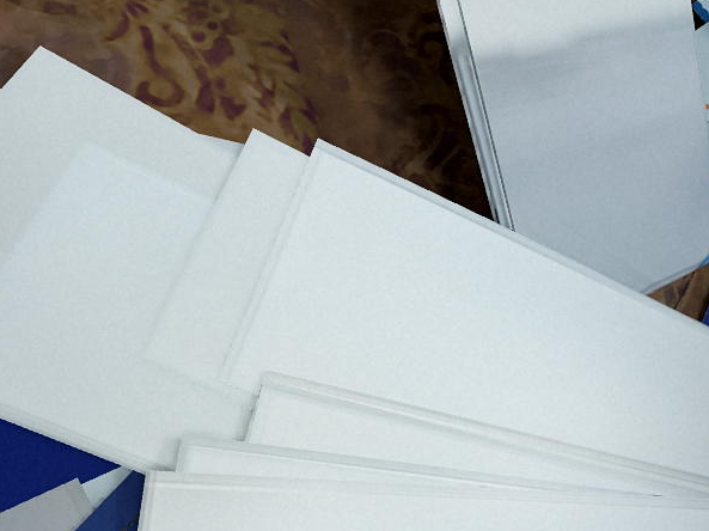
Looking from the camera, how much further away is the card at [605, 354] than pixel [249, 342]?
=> 3.2 cm.
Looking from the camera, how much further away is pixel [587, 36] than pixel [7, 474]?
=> 5.5 cm.
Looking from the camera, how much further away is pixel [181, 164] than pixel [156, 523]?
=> 4.3 cm.
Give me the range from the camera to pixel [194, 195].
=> 21.1 cm.
